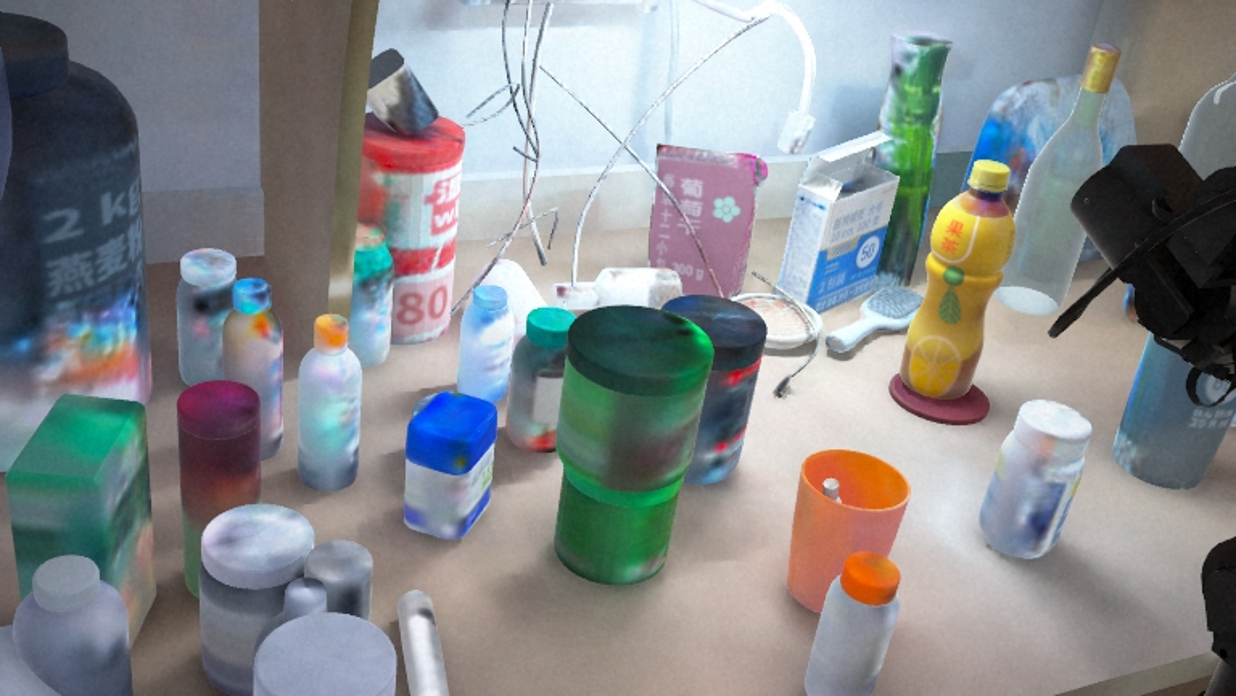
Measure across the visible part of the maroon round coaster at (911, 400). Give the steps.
Real span ≈ 8.8 cm
Opposite edges: (890, 393), (989, 408)
Span in pixels = √((989 - 890)² + (408 - 393)²) = 100 px
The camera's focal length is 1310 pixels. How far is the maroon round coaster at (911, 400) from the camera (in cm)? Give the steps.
Distance from the camera = focal length · real span / span in pixels = 1310 · 8.8 / 100 = 115.3 cm
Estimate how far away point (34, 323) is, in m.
0.862
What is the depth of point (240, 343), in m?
0.910
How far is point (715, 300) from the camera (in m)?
1.006
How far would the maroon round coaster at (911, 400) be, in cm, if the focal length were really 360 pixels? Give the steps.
Distance from the camera = focal length · real span / span in pixels = 360 · 8.8 / 100 = 31.7 cm
